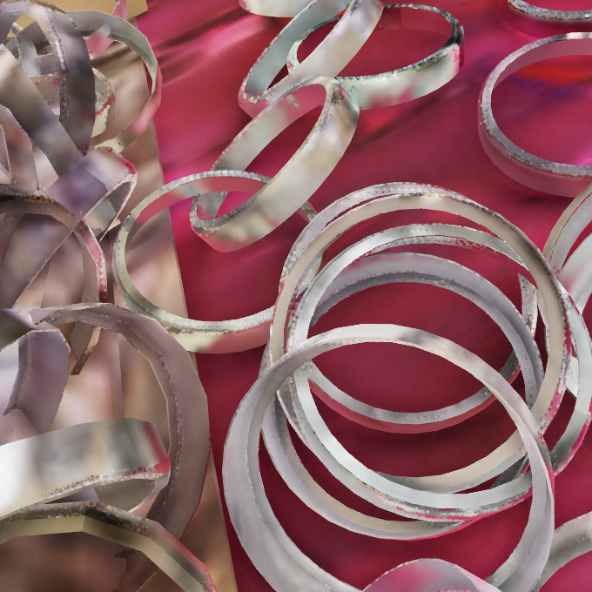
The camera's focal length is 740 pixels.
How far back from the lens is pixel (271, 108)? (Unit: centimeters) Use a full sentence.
The z-distance from the camera to pixel (271, 108) is 26.9 centimetres.

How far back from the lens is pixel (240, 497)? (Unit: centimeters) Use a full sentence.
The z-distance from the camera to pixel (240, 497) is 16.8 centimetres.

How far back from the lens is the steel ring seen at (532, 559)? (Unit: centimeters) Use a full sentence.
The z-distance from the camera to the steel ring seen at (532, 559) is 15.3 centimetres.

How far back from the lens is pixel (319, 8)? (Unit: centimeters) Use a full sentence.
The z-distance from the camera to pixel (319, 8) is 30.9 centimetres.

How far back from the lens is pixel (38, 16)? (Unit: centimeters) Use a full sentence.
The z-distance from the camera to pixel (38, 16) is 24.4 centimetres.

